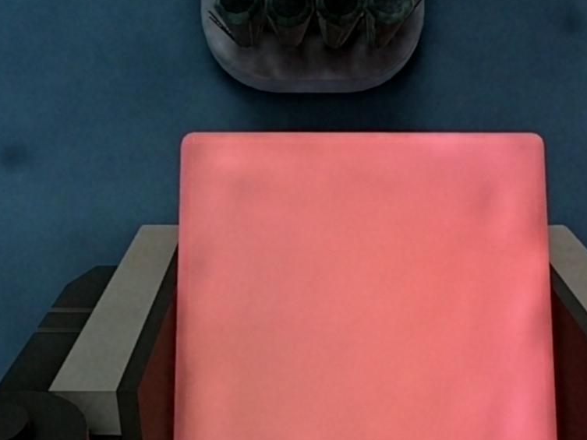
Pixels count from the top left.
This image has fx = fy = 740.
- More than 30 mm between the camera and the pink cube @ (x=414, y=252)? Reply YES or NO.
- YES
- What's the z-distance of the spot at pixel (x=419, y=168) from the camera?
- 72 mm
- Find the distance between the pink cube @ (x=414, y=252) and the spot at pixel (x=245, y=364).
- 19 mm
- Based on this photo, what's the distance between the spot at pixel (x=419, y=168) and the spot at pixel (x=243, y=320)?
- 22 mm
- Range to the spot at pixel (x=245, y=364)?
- 69 mm
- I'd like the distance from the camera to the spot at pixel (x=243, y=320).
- 69 mm
